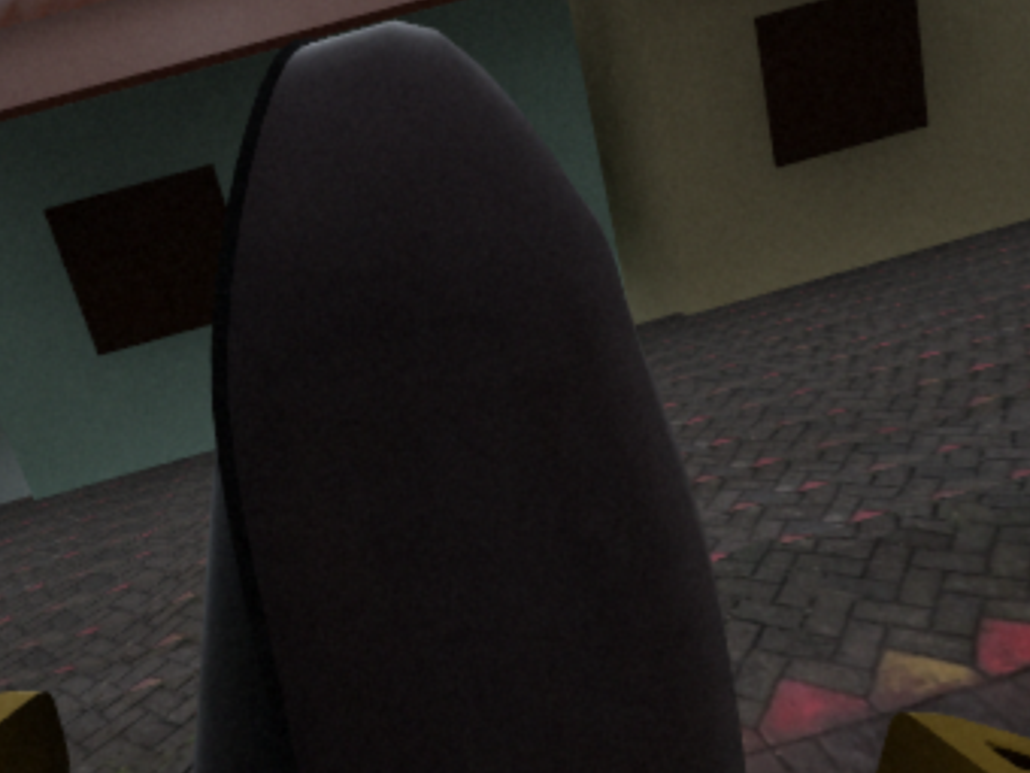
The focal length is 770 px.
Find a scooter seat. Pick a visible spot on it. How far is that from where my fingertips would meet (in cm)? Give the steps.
Where the fingertips would meet: at (462, 728), depth ≈ 9.0 cm
Scooter seat: at (383, 456), depth ≈ 7.4 cm
Ahead = object depth − fingertip depth = 7.4 − 9.0 = -1.6 cm
Right of the fingertips ≈ -0.9 cm
Down from the fingertips ≈ -3.3 cm
Total distance = √(ahead² + right² + down²) = √((-1.6)² + (-0.9)² + (-3.3)²) = 3.8 cm
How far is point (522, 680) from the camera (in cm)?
8.2
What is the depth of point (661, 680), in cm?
9.1
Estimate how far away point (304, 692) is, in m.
0.078
